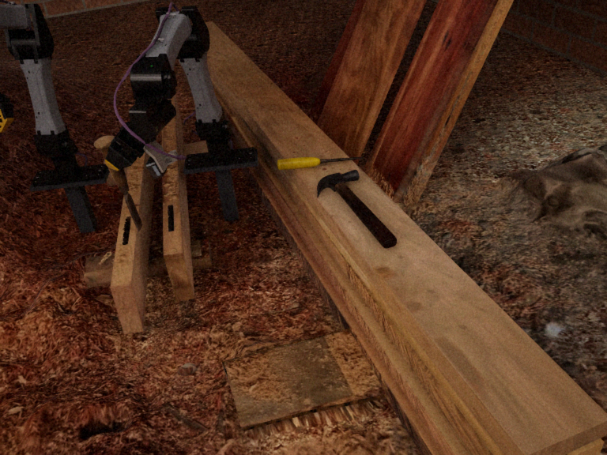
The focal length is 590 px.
Query: How far does the reddish wooden plank at pixel (452, 49) lie from the point of view of this shot, in m?
Result: About 1.64 meters
Query: what depth is the wooden handled chisel at pixel (119, 179) at
(in m)
Result: About 1.34 meters
Query: I want to know how far the leaning board at pixel (469, 81) is from the camera. (in m)
Result: About 1.62 meters
Query: Looking at this photo, what's the depth of point (344, 189), in m?
Result: About 1.40 meters
Query: Am I right that point (606, 184) is closer to the camera than the flat wooden board at pixel (295, 368), or not?
Result: No
